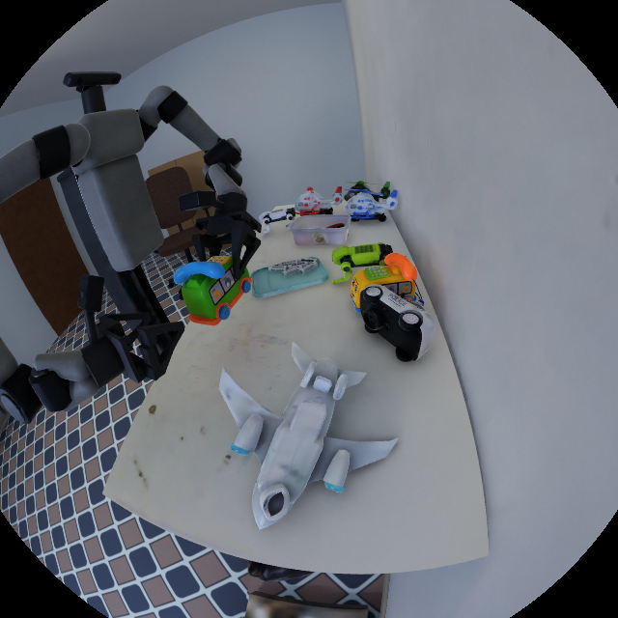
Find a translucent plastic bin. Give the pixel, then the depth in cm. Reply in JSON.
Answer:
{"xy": [314, 233], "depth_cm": 69.6}

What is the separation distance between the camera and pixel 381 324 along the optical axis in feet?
1.26

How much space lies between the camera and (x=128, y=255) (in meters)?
0.50

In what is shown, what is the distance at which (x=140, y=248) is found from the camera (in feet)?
1.77

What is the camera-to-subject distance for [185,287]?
33.7 centimetres

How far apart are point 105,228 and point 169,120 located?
0.34 meters

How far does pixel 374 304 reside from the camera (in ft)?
1.28

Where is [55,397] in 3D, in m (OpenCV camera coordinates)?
(-0.300, 0.105, 0.180)

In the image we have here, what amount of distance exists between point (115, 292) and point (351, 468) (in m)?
0.79

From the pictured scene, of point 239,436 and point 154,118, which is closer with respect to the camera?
point 239,436

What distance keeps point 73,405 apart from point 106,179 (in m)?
0.49

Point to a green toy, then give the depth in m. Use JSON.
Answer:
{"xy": [364, 252], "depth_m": 0.500}

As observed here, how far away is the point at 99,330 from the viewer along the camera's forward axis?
0.842 feet

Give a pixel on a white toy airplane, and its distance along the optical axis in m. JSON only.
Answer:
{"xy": [303, 433], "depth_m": 0.240}

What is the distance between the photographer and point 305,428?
243mm

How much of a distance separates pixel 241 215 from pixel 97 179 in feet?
1.31

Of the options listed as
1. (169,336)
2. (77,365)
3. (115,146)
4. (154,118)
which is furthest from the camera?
(169,336)

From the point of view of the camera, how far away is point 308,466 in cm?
22.1

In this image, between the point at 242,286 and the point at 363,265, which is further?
the point at 363,265

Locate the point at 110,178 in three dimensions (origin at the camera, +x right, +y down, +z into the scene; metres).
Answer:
(-0.459, -0.302, 0.405)
